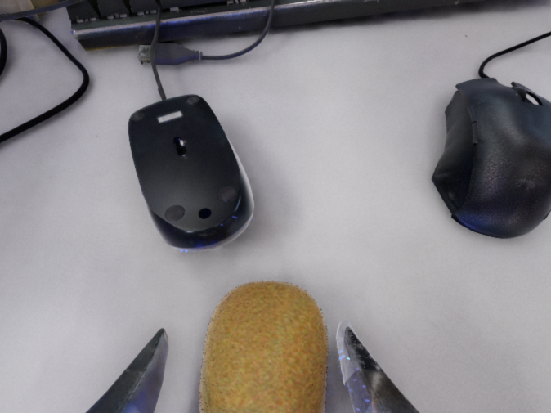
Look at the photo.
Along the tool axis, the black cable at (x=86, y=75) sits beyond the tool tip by 16.9 cm.
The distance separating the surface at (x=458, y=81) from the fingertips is 25.1 cm.
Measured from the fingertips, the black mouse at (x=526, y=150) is 17.3 cm away.
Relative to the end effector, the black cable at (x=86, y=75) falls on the left.
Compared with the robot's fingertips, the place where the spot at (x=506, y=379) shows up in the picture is lower.
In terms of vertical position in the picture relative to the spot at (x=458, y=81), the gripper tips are further down.
